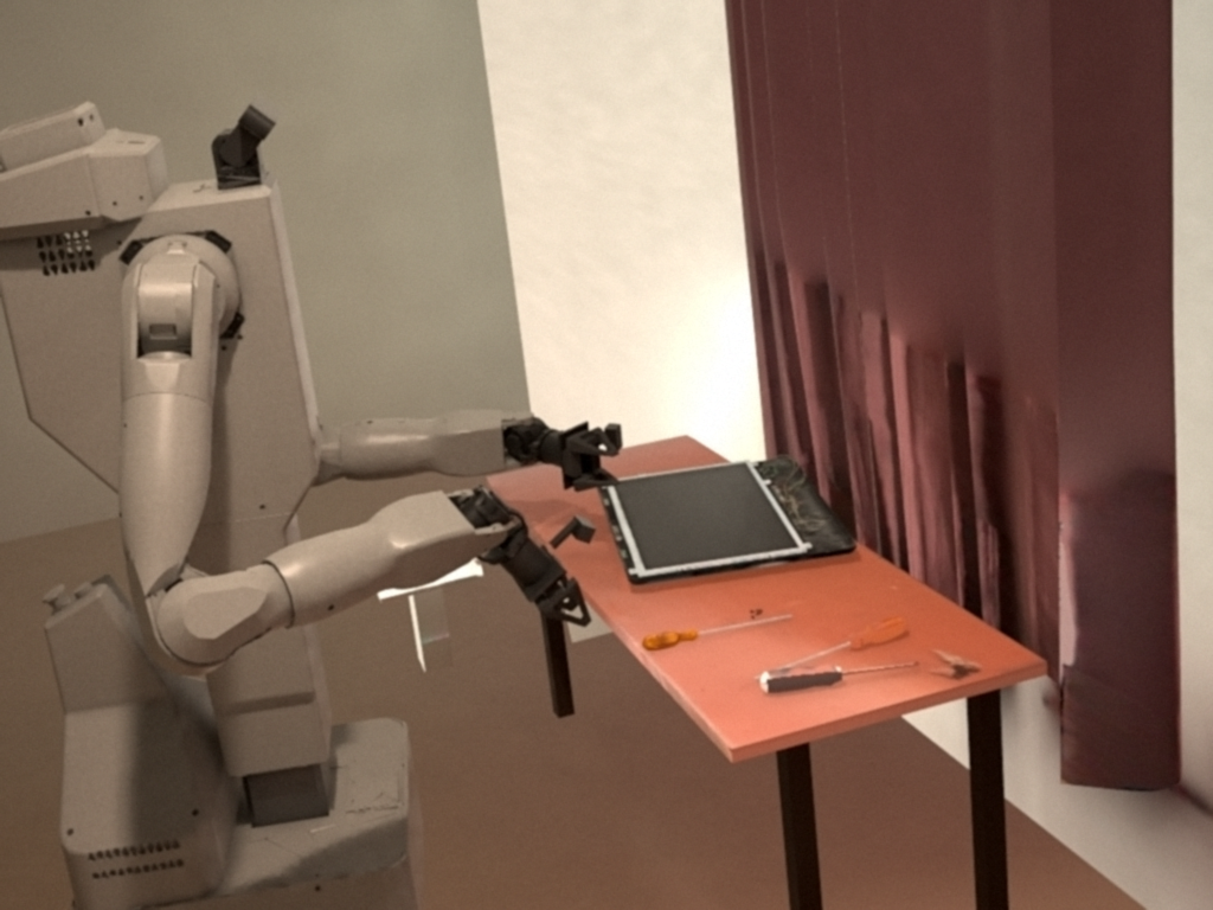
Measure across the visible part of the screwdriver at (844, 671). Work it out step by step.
Real size ≈ 21.9 cm
Edges: (760, 683), (917, 662)
Size in the image = √((917 - 760)² + (683 - 662)²) = 158 px
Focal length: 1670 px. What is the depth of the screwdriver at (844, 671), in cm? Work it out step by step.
Depth = focal length × real size / size in the image = 1670 × 21.9 / 158 = 231.5 cm
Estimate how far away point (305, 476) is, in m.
2.42
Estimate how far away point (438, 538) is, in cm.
221.6
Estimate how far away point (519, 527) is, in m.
2.35
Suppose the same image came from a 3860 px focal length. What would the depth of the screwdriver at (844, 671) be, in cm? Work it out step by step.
Depth = focal length × real size / size in the image = 3860 × 21.9 / 158 = 535.0 cm
